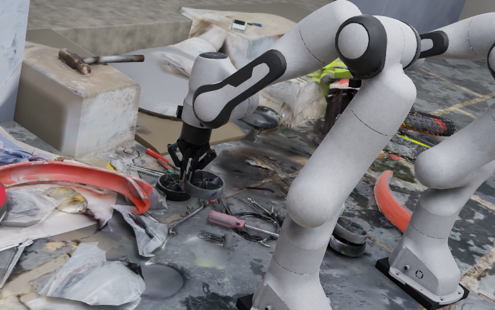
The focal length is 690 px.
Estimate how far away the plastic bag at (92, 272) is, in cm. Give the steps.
Physical span: about 18.8 cm
Edges: (62, 266), (145, 283)
Span in pixels = sqrt((145 - 62)^2 + (283 - 266)^2) = 85 px
Depth = focal length * physical span / span in pixels = 690 * 18.8 / 85 = 152.6 cm
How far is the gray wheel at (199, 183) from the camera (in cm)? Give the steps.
Physical span: about 10.3 cm
Edges: (185, 180), (223, 190)
Span in pixels = sqrt((223 - 185)^2 + (190 - 180)^2) = 39 px
Depth = focal length * physical span / span in pixels = 690 * 10.3 / 39 = 182.2 cm
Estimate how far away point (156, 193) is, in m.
1.874
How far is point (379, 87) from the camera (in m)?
1.322
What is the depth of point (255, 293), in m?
1.611
